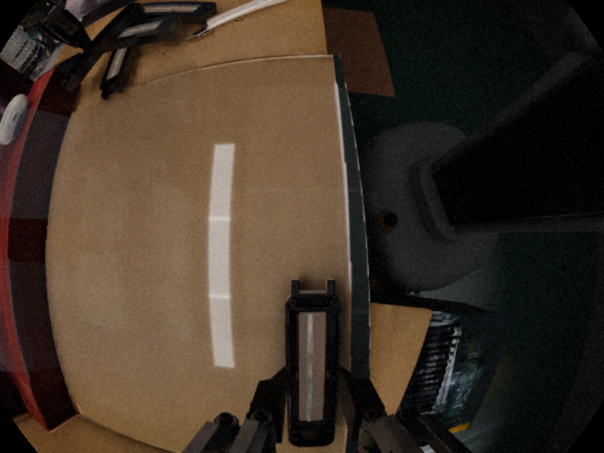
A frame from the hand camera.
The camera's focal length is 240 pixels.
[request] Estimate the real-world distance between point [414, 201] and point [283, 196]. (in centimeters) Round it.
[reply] 59 centimetres
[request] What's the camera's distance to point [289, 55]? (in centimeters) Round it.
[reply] 16 centimetres
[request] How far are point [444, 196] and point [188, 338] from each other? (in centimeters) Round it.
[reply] 62 centimetres
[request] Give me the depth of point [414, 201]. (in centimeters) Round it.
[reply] 63 centimetres
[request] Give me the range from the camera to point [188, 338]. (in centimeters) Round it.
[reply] 14 centimetres
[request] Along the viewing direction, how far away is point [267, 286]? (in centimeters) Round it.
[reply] 15 centimetres
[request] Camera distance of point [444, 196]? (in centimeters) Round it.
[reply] 54 centimetres
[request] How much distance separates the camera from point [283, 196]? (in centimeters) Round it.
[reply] 15 centimetres
